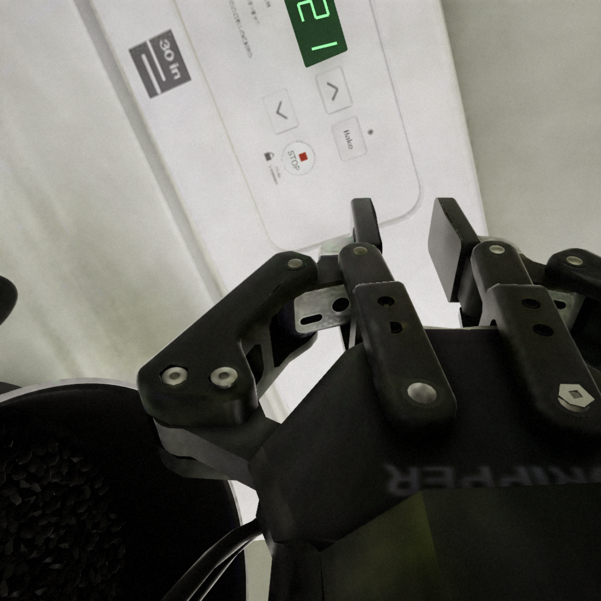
- pixel [228, 172] or pixel [13, 257] nearer to camera
Options: pixel [228, 172] | pixel [13, 257]
- pixel [228, 172]
- pixel [597, 424] or pixel [356, 530] nearer to camera
Options: pixel [597, 424] | pixel [356, 530]
- pixel [356, 530]
- What depth would a depth sensor at the camera report for pixel [29, 486]?
Options: 0.398 metres | 0.260 metres | 0.929 metres | 0.608 metres
- 0.260 metres
- Say the depth of pixel [554, 30].
Options: 0.286 metres | 0.142 metres
- 0.286 metres
